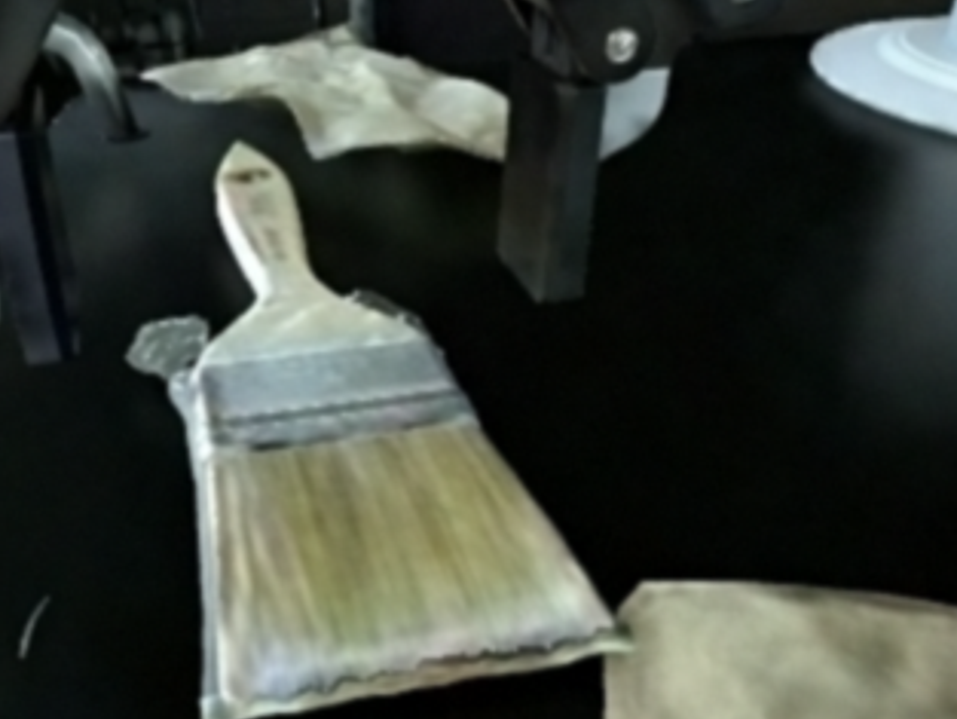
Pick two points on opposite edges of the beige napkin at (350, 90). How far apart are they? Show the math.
Real size ≈ 12.8 cm
Edge pixels: (165, 87), (501, 93)
Apparent size = √((501 − 165)² + (93 − 87)²) = 336 px
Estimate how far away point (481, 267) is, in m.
0.256
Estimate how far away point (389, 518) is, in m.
0.155
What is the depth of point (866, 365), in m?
0.214
